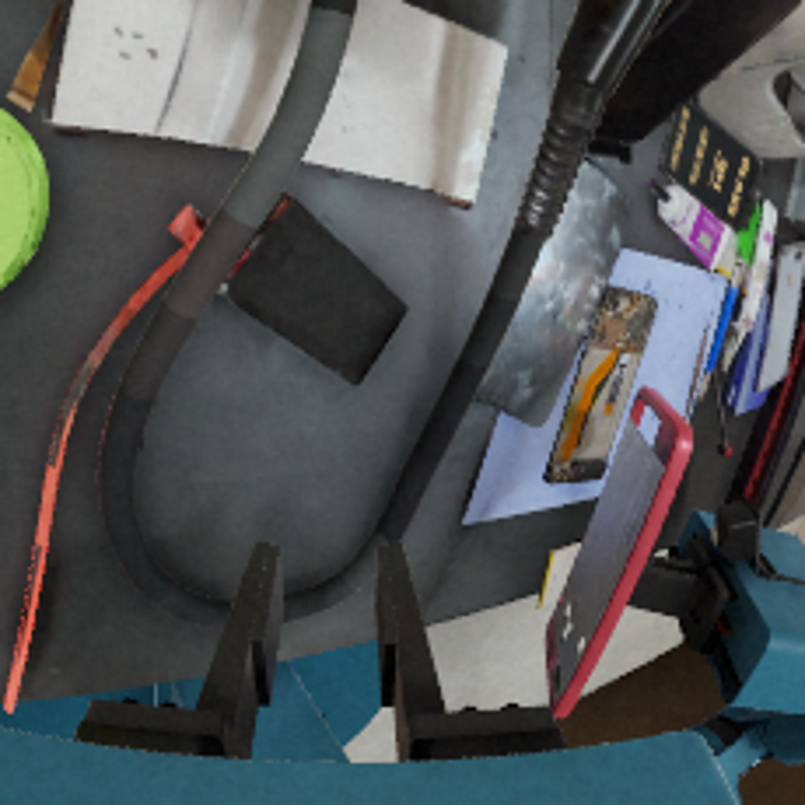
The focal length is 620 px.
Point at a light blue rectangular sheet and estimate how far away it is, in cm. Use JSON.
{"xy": [649, 274], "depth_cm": 40.1}
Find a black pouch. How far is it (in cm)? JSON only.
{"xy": [320, 271], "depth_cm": 28.2}
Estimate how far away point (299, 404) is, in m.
0.32
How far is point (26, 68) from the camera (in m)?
0.20
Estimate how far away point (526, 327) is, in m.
0.35
